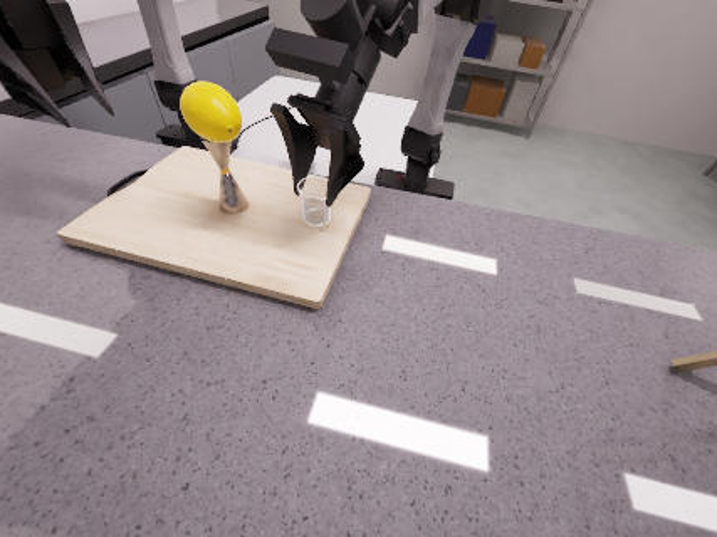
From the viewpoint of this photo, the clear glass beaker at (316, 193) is 19.4 inches away.
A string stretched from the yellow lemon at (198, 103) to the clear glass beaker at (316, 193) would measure 7.2 inches.
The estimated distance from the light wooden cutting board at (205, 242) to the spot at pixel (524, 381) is 17.9 inches.
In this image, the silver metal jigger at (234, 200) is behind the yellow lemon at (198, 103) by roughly 4.5 inches.
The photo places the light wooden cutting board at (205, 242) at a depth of 18.2 inches.
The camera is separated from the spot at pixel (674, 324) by 17.4 inches.
